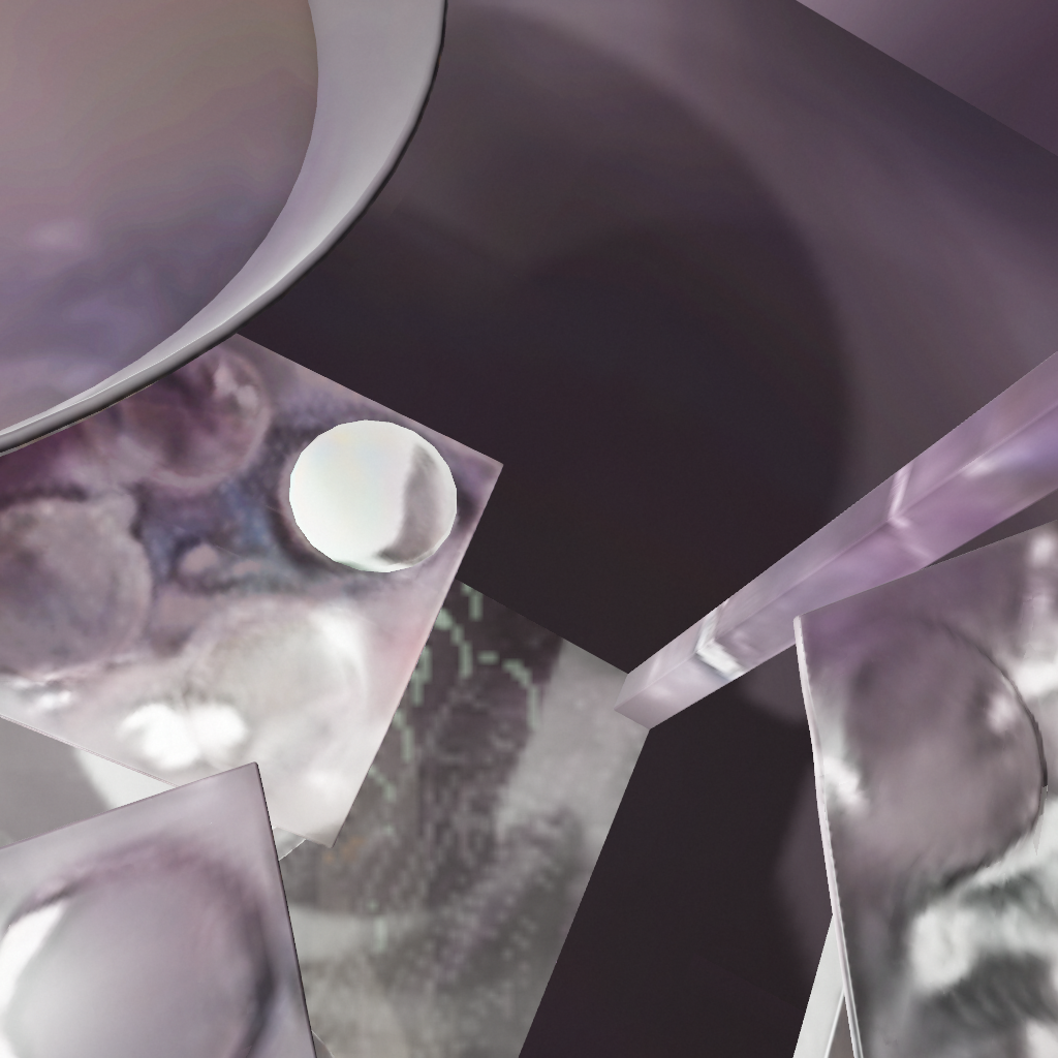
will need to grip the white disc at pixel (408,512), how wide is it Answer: 10.6 centimetres.
